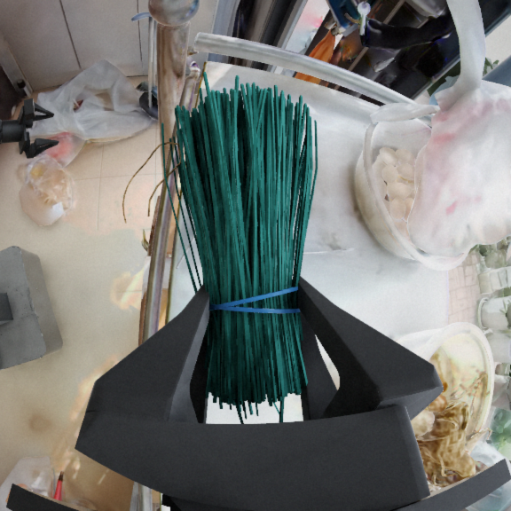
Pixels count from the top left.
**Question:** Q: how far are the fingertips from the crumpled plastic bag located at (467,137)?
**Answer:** approx. 15.1 cm

